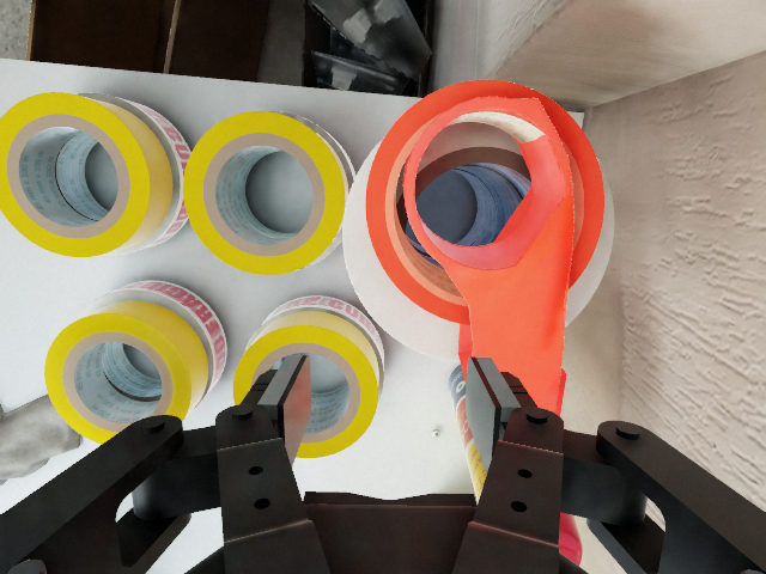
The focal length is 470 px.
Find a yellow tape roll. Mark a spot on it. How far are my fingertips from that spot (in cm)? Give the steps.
Where the fingertips would meet: pixel (388, 387), depth: about 15.2 cm
Yellow tape roll: pixel (35, 153), depth: about 38.1 cm
Forward = object depth - fingertip depth = 38.1 - 15.2 = 22.9 cm
Right of the fingertips: about -28.5 cm
Down from the fingertips: about -14.1 cm
Distance = sqrt(forward^2 + right^2 + down^2) = sqrt(22.9^2 + (-28.5)^2 + (-14.1)^2) = 39.2 cm
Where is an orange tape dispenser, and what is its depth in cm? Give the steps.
Location: (527, 335)
Edges: (365, 211), (589, 260)
Apparent span = sqrt((589 - 365)^2 + (260 - 211)^2) = 229 px
Actual span: about 9.8 cm
Distance = focal length * actual span / apparent span = 470 * 9.8 / 229 = 20.1 cm
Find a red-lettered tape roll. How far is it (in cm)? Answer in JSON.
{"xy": [174, 301], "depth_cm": 43.9}
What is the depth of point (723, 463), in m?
0.24
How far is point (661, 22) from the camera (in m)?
0.22
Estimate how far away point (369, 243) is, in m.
0.25
